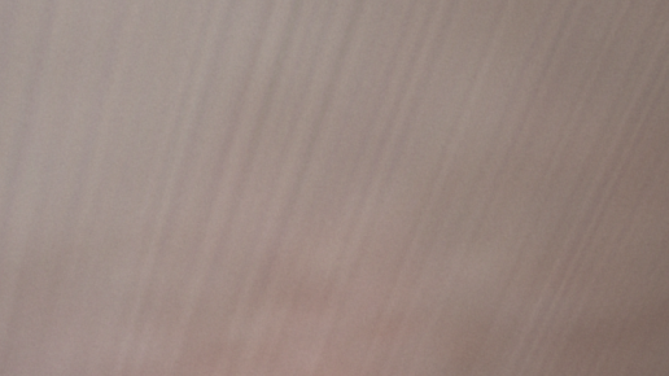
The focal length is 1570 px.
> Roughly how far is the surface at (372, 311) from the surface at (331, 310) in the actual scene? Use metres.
Straight line: 0.13 m.
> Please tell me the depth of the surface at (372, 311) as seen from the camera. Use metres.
I'd estimate 4.27 m.
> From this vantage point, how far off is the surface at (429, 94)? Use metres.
Roughly 3.84 m.
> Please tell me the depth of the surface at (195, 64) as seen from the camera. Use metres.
It's 3.56 m away.
